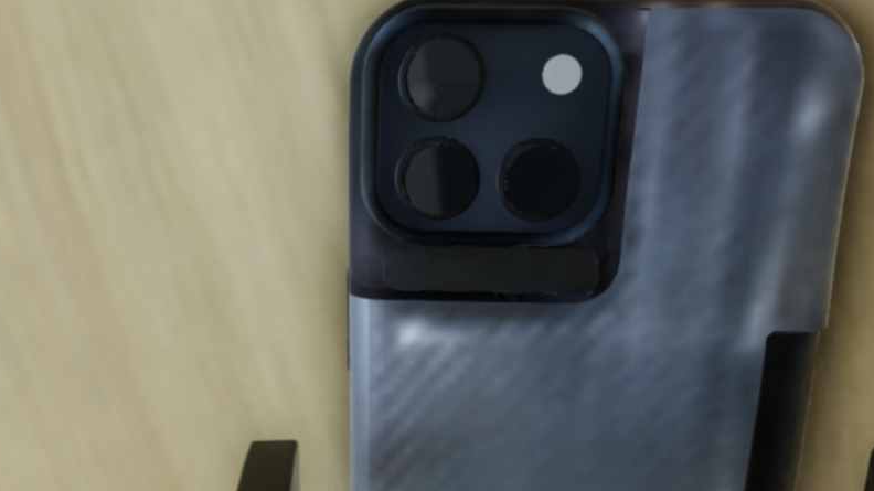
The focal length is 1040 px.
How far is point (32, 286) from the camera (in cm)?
16.8
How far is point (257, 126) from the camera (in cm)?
16.0
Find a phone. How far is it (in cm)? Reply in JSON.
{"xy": [552, 221], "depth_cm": 15.3}
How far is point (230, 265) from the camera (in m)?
0.168
